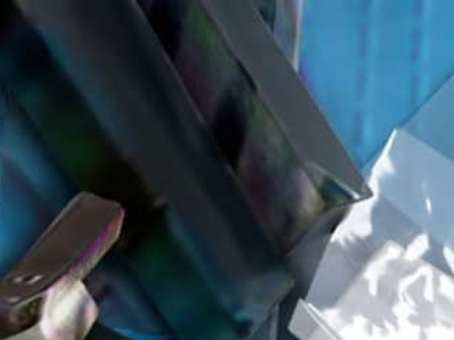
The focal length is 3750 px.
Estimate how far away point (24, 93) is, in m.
0.553
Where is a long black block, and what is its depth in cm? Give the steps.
Location: (167, 165)
Opposite edges: (78, 189), (196, 107)
Span in pixels = sqrt((196 - 78)^2 + (189 - 107)^2) = 144 px
True span: about 2.1 cm
Depth = focal length * true span / span in pixels = 3750 * 2.1 / 144 = 54.7 cm
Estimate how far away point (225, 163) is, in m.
0.544
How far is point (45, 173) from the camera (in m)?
0.556
